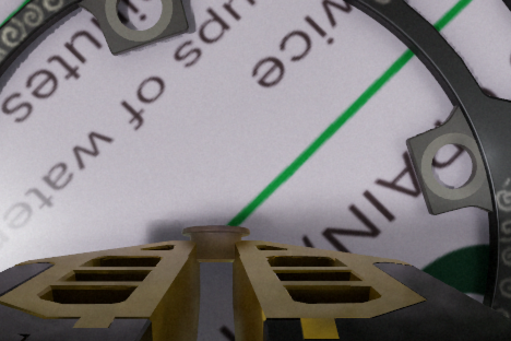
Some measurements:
Determine the axial distance between the fingertips and the grey chainring located at (499, 173). Measure in cm. Format: JSON

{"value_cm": 0.8}

lateral/vertical alignment correction for the grey chainring located at (499, 173)
Measure in cm. Format: JSON Count right and down as positive.

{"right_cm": 5.6, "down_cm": -1.7}

